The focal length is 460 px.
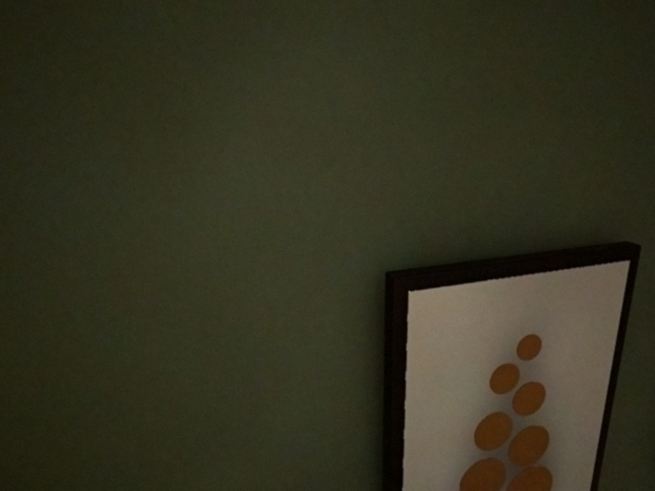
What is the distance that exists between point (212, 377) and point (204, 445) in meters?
0.094

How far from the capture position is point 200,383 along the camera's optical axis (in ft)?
1.782

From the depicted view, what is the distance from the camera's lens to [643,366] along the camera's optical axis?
76.3 cm

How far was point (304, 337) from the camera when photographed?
567 millimetres

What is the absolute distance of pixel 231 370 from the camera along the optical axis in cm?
55.0

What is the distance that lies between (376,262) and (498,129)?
0.224 m

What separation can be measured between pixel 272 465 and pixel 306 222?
0.329 meters

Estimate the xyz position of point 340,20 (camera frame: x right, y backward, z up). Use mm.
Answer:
(14, -481, 237)

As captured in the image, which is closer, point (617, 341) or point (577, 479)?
point (617, 341)

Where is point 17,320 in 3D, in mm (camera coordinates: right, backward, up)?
(-318, -469, -77)

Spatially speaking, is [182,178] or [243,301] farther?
[243,301]

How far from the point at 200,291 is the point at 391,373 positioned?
0.842ft

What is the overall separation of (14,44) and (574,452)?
88.9cm

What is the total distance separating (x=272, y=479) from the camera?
607 mm

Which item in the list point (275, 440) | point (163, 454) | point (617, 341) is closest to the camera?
point (163, 454)

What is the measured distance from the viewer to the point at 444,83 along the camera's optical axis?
532mm

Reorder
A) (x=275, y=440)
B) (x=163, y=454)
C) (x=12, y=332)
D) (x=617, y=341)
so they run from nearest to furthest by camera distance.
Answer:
1. (x=12, y=332)
2. (x=163, y=454)
3. (x=275, y=440)
4. (x=617, y=341)

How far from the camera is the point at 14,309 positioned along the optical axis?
465 millimetres

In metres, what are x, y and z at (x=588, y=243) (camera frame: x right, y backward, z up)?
(0.377, -0.658, 0.003)

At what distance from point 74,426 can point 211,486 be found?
185mm

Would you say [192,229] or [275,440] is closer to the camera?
[192,229]

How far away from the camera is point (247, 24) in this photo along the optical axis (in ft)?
1.500

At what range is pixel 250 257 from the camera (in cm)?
52.1
